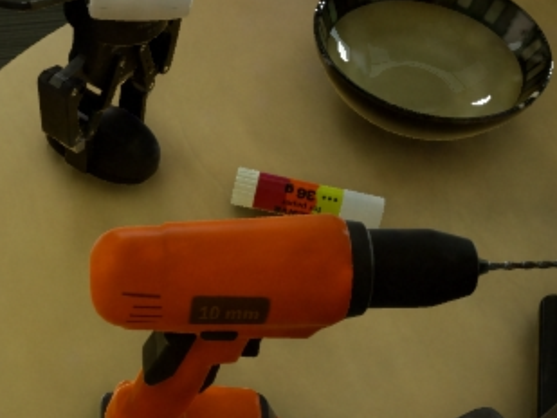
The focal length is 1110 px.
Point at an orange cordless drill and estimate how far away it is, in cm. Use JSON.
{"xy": [343, 267], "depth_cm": 53.6}
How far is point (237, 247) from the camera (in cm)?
53.7
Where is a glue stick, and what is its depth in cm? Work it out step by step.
Location: (265, 193)
Edge pixels: (234, 185), (340, 208)
Apparent size = sqrt((340 - 234)^2 + (208 - 185)^2) = 108 px
Physical size: about 8.2 cm
Distance = focal length * physical size / apparent size = 1110 * 8.2 / 108 = 84.3 cm
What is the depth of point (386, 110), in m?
0.865
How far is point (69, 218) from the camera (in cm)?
83.6
